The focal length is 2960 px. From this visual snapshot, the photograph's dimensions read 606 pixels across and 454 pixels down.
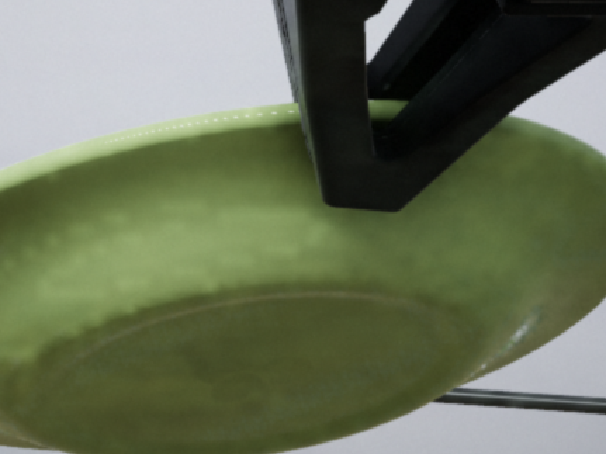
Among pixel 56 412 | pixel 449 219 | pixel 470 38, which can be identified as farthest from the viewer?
pixel 56 412

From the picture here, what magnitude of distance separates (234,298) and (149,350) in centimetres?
2.5

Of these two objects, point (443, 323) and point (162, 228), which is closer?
point (162, 228)

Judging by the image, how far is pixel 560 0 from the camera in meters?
0.404

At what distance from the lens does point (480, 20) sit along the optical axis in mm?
480

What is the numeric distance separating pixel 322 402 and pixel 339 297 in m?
0.052

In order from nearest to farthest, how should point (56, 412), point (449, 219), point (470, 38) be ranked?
point (470, 38), point (449, 219), point (56, 412)

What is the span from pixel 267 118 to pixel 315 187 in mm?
19

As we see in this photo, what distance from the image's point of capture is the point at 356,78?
453mm

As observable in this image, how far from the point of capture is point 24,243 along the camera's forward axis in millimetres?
496

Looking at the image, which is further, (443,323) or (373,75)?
(443,323)

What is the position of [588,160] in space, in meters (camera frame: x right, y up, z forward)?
(0.049, 0.011, 0.511)

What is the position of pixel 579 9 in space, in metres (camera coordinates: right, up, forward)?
(0.038, 0.030, 0.406)

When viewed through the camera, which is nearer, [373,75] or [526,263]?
[373,75]

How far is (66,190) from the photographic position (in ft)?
1.593

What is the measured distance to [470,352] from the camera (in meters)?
0.545

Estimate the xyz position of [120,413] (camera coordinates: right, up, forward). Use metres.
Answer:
(-0.034, -0.035, 0.548)

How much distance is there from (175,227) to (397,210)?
3.7cm

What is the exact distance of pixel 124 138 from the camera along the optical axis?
0.478 metres

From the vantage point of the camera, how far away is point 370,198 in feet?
1.589

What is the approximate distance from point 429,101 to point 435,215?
1.39 inches

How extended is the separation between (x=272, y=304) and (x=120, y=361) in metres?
0.032

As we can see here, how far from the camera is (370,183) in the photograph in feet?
1.578
